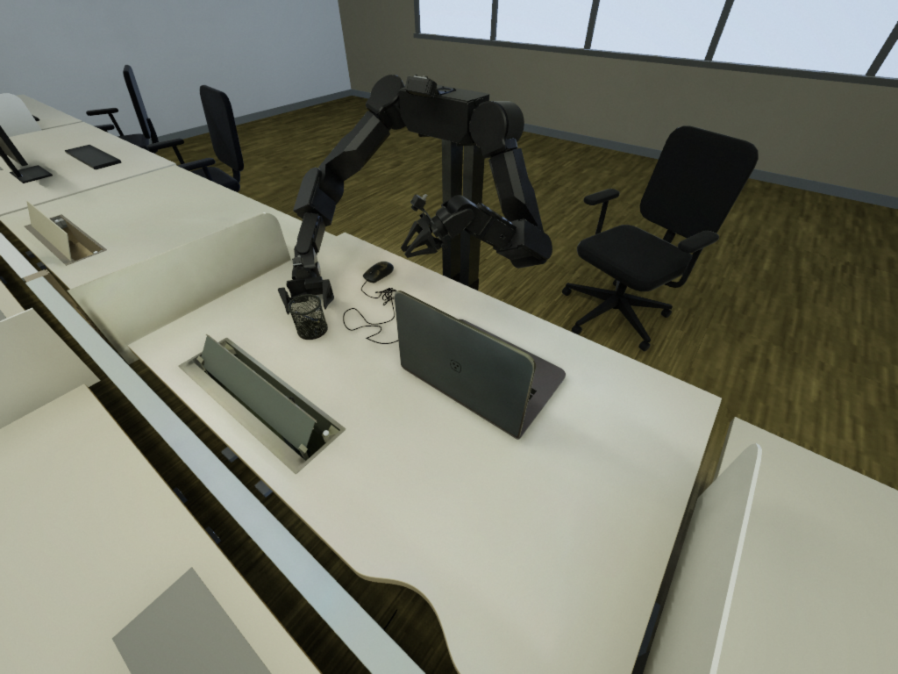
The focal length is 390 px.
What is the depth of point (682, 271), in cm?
203.9
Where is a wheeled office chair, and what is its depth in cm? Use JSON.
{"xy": [633, 261], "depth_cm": 205.1}
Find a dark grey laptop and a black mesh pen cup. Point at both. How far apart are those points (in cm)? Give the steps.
Dark grey laptop: pixel (430, 346), depth ≈ 87.4 cm
Black mesh pen cup: pixel (308, 331), depth ≈ 112.7 cm
Gap in the image plane ≈ 36.3 cm
Depth gap = 112.7 - 87.4 = 25.3 cm
Distance = sqrt(gap in the image plane^2 + depth gap^2) = sqrt(36.3^2 + 25.3^2) = 44.2 cm
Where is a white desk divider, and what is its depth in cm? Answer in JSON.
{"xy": [207, 261], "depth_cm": 118.4}
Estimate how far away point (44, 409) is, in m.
0.982
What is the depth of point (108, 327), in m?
1.053
